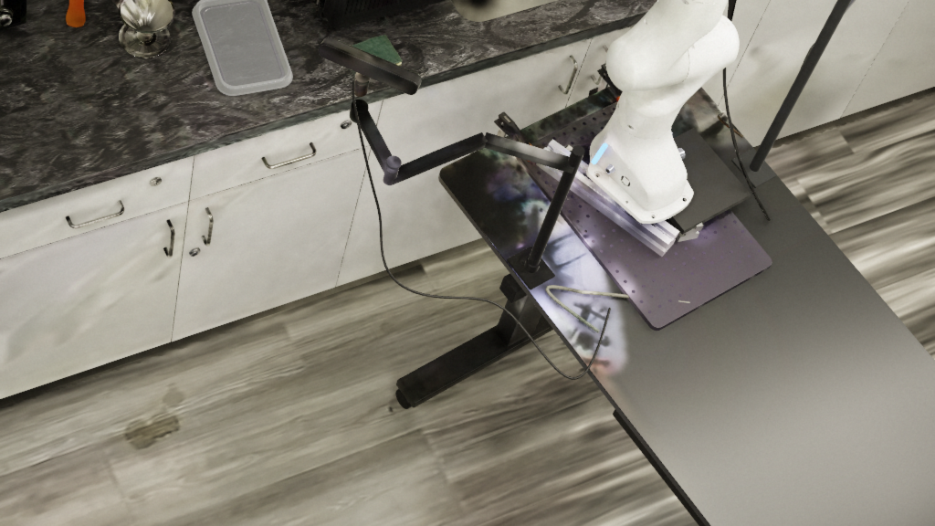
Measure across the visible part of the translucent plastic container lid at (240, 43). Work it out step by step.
Actual span ≈ 14.8 cm
Edges: (206, 56), (277, 31)
Apparent span = √((277 − 206)² + (56 − 31)²) = 75 px
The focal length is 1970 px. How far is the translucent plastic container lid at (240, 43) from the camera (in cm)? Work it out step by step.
Distance from the camera = focal length × actual span ÷ apparent span = 1970 × 14.8 ÷ 75 = 388.7 cm
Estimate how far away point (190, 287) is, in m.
4.134
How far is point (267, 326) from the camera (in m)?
4.489
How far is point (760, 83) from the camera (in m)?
4.607
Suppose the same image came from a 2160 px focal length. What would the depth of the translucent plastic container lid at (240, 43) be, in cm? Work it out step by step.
Distance from the camera = focal length × actual span ÷ apparent span = 2160 × 14.8 ÷ 75 = 426.2 cm
